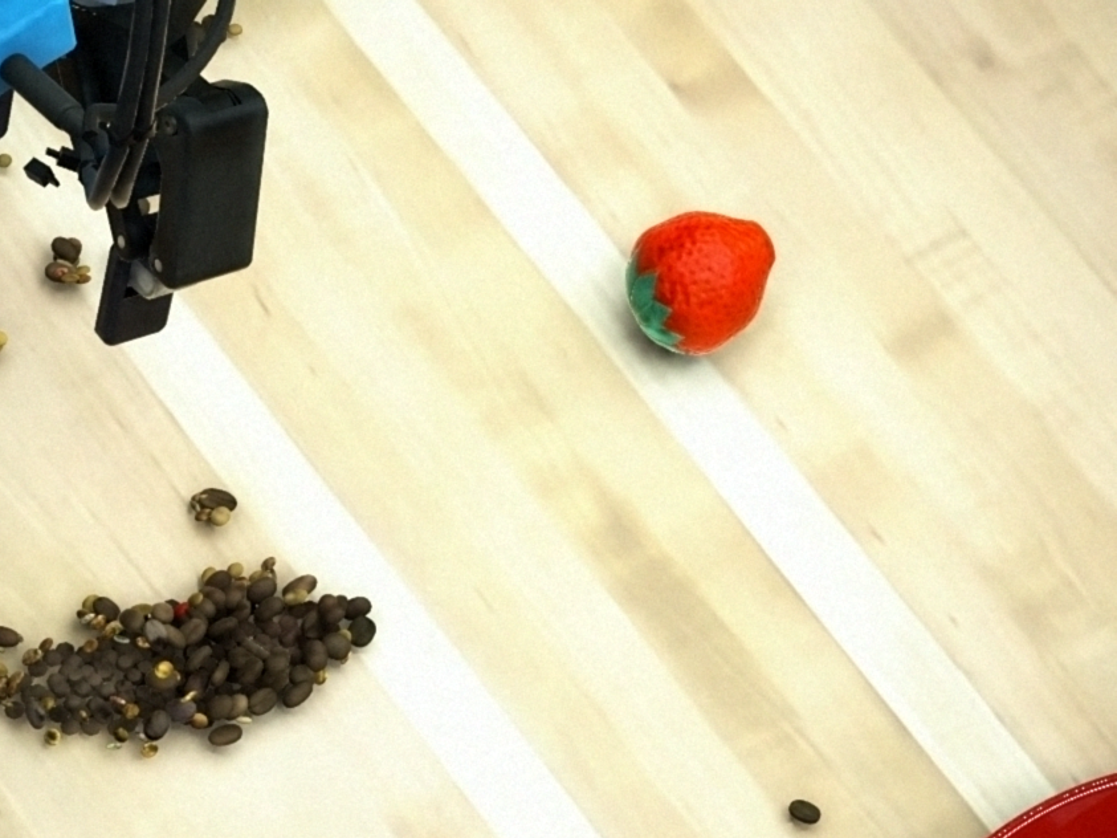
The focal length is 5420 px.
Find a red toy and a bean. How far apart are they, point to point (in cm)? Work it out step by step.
Red toy: pixel (692, 284), depth ≈ 171.6 cm
Bean: pixel (362, 633), depth ≈ 168.2 cm
Offset across the image ≈ 15.1 cm
Depth offset = 171.6 − 168.2 = 3.4 cm
Straight-line distance = √(offset across the image² + depth offset²) = √(15.1² + 3.4²) = 15.5 cm
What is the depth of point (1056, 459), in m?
1.75
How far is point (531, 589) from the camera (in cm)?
170.3
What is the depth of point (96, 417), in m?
1.71
